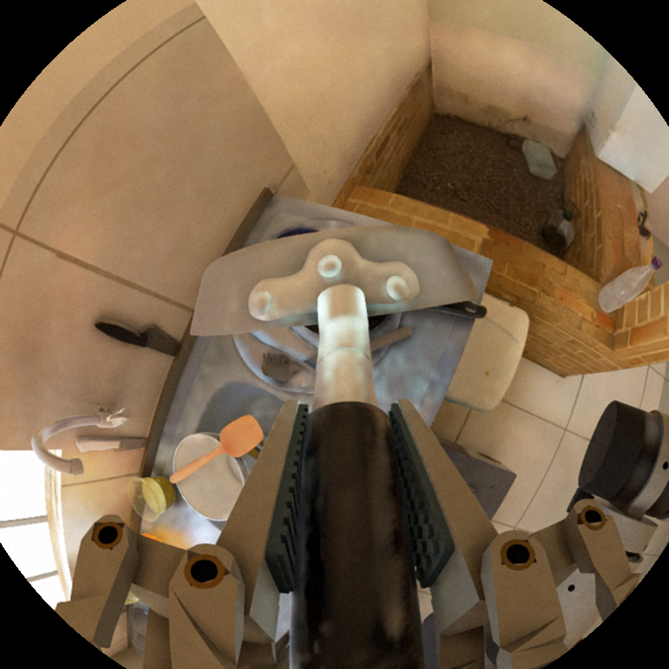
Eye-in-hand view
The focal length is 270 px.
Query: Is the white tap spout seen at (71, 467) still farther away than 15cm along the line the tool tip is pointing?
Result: no
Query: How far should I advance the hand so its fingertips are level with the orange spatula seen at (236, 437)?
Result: 30.0cm
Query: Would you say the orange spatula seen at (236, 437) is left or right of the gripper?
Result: left
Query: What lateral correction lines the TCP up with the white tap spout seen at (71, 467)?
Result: left by 32.0cm
